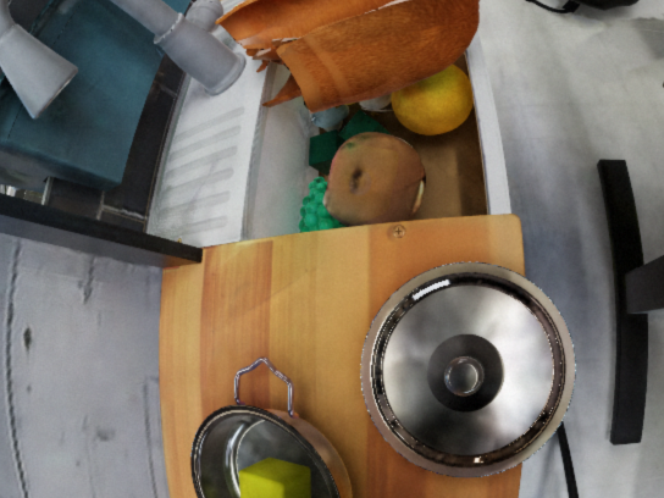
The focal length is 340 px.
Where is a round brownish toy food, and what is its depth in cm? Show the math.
Pixel: (360, 170)
Opposite edges: (329, 171), (424, 193)
Size in pixels = sqrt((424 - 329)^2 + (193 - 171)^2) = 98 px
Physical size: about 7.1 cm
Distance = focal length * physical size / size in pixels = 340 * 7.1 / 98 = 24.6 cm
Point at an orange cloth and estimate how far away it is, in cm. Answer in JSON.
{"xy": [342, 40], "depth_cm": 16.1}
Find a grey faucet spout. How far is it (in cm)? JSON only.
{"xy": [137, 3], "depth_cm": 13.7}
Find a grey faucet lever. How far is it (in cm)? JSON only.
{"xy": [210, 6], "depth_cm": 19.1}
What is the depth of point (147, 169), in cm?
24.4
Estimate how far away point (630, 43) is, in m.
0.597
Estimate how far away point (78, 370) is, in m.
0.162
